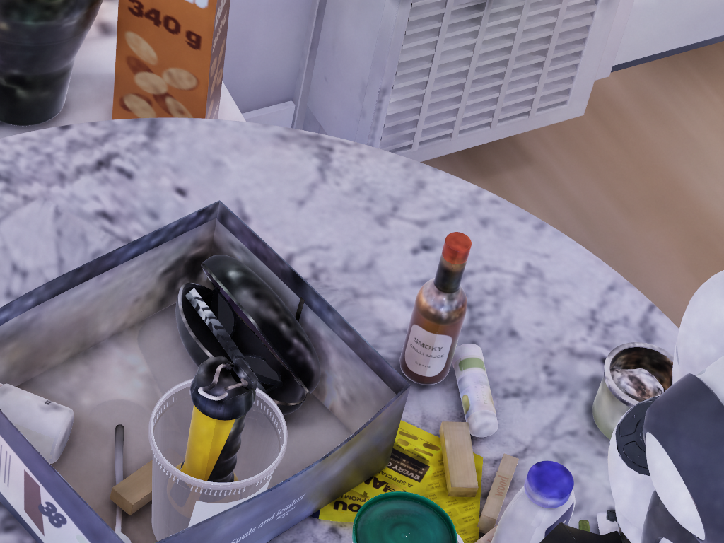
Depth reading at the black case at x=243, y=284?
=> Approximately 2.05 m
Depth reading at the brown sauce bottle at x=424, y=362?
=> Approximately 2.11 m
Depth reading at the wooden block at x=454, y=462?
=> Approximately 2.06 m
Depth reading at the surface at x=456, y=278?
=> Approximately 2.04 m
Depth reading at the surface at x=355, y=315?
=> Approximately 2.18 m
